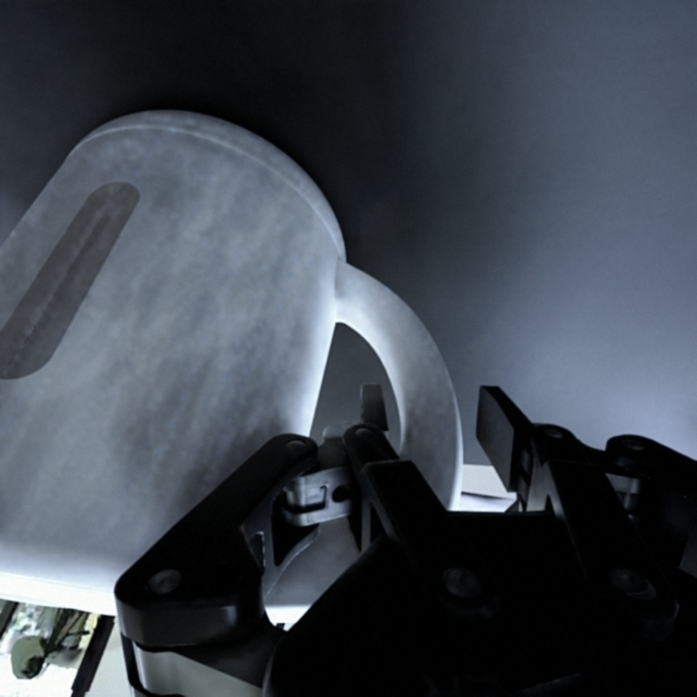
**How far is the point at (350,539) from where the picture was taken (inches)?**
5.2 inches

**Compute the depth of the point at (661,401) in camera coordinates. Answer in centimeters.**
28.8 centimeters

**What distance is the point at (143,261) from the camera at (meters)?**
0.129 meters

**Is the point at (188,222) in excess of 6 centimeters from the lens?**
yep

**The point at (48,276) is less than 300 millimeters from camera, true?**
yep

